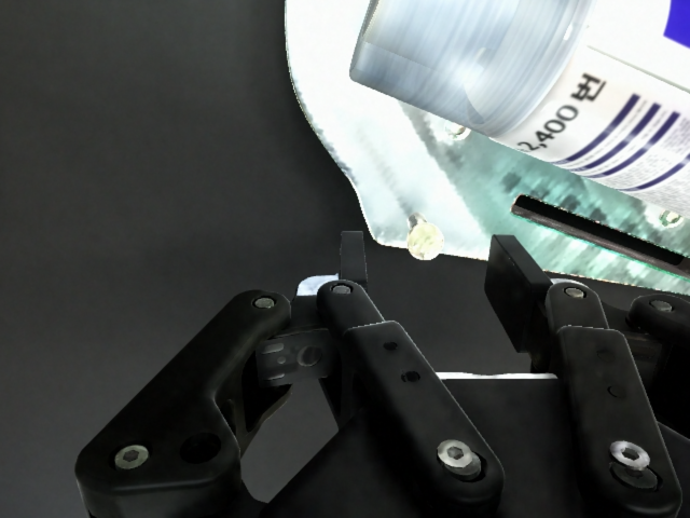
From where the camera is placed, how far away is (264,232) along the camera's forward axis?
9.33 inches

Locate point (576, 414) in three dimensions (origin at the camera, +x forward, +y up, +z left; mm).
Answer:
(83, -25, -37)

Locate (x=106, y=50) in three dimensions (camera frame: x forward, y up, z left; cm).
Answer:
(20.2, 8.2, 9.4)

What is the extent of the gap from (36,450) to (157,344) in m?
0.106

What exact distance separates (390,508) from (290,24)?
162mm

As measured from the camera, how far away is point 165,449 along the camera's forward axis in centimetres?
7.8

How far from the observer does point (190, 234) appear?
0.237 metres

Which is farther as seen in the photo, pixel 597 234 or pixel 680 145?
pixel 597 234

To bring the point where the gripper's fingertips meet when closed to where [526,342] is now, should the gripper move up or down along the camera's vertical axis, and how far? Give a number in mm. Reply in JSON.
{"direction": "down", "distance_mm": 23}

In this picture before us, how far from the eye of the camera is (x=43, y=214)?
0.756 feet

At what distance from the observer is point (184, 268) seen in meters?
0.244

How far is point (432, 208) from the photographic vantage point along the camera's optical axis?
21.2 centimetres

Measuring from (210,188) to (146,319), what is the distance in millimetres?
78

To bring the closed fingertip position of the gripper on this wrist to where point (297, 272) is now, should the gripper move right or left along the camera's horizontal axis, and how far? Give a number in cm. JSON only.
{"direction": "left", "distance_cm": 4.9}

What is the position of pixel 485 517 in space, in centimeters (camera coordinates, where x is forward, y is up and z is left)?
(7.0, -3.5, -1.9)

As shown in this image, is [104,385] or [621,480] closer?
[621,480]

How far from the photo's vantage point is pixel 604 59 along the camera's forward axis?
131mm

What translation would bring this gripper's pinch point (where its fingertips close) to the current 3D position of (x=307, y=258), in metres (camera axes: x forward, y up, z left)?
(0.072, -0.001, 0.044)

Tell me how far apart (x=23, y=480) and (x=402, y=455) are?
31.2 centimetres

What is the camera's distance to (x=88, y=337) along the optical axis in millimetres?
259

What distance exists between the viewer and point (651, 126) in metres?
0.140

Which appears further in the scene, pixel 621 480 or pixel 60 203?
pixel 60 203

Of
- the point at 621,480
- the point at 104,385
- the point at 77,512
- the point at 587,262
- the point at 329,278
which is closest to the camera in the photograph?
the point at 621,480

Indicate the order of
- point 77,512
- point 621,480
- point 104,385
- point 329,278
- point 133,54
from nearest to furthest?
point 621,480 < point 329,278 < point 133,54 < point 104,385 < point 77,512

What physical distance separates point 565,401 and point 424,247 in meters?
0.102

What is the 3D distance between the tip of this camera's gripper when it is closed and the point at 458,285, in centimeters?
8.7

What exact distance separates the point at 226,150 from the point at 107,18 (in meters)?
0.065
